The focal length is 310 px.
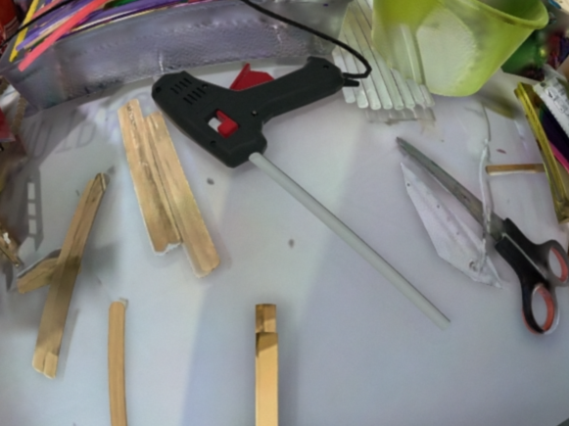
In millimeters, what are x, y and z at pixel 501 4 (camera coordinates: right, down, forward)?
(185, -183, 179)

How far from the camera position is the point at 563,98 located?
18.2 cm

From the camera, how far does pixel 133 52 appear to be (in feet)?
0.62

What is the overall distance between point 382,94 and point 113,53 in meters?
0.20

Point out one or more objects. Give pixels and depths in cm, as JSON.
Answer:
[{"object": "stick", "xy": [262, 315], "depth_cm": 14.5}, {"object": "black hot glue gun", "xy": [205, 105], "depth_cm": 18.1}]

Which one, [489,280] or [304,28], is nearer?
[489,280]

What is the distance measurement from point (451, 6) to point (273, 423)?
242 millimetres

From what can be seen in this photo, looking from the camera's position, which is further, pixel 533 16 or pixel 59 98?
pixel 59 98

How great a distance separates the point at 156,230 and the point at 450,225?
18.0 centimetres

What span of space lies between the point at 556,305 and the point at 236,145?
24.2cm

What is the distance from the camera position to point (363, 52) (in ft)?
0.73

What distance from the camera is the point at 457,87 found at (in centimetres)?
19.9

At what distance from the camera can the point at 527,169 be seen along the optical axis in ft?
0.63

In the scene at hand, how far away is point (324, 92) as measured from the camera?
0.641 ft

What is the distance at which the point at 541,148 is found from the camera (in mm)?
170

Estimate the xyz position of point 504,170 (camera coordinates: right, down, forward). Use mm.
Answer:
(165, -34, 192)

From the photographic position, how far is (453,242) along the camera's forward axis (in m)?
0.17

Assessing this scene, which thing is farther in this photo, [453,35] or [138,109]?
[138,109]
